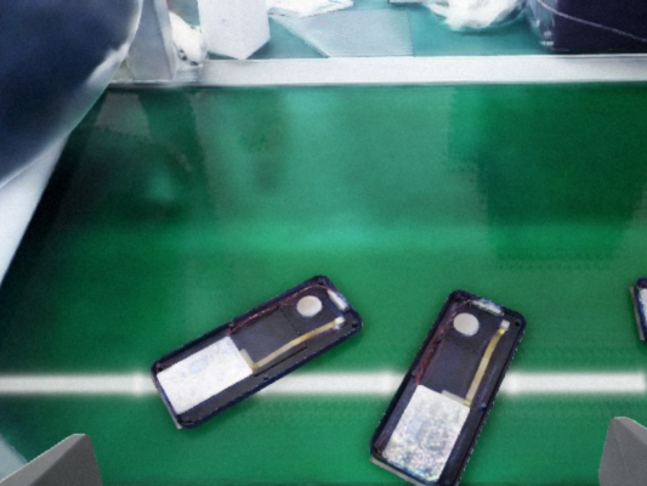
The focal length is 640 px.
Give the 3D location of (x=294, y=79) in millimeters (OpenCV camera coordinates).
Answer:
(-29, -162, 635)

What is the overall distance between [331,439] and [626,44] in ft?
1.67

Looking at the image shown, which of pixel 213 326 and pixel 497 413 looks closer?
pixel 497 413

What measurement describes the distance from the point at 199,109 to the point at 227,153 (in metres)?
0.07

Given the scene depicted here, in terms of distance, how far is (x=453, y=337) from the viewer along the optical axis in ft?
1.41

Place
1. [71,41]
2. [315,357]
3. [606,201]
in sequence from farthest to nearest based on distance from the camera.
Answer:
[606,201] > [71,41] > [315,357]

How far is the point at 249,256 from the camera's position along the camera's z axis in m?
0.49

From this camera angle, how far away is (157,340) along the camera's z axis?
1.453 ft

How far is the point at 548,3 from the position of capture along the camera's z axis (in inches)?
25.46

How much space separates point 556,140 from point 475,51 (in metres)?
0.15

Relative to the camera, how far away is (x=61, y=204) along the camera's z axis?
1.760ft

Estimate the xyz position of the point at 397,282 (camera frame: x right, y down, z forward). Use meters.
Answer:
(0.054, 0.029, 0.468)

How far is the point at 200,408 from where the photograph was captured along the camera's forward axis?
0.40 metres

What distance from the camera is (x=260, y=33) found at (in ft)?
2.18

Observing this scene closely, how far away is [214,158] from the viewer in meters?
0.57

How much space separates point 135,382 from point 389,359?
0.17 m

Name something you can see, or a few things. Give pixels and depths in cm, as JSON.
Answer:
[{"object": "opened phone housing", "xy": [481, 337], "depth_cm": 42.8}]

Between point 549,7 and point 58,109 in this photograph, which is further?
point 549,7
